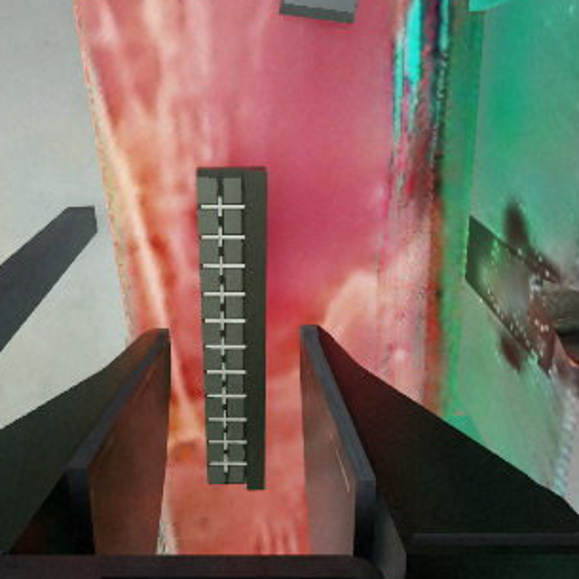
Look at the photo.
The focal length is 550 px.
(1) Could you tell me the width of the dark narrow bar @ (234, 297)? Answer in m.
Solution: Approximately 0.017 m.
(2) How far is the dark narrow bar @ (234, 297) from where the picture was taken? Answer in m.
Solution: Roughly 0.141 m.
